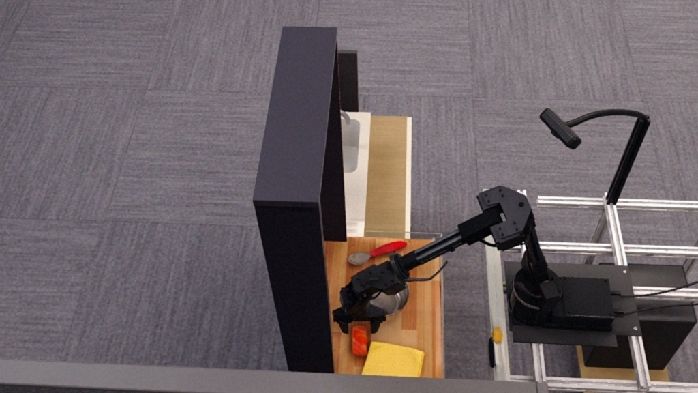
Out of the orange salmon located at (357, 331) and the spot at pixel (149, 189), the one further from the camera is the spot at pixel (149, 189).
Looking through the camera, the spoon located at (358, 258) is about 1.59m away.
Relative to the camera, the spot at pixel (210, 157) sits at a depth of 2.57m.
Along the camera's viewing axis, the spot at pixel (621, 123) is 2.62m out.
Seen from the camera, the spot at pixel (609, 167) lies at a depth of 2.50m.
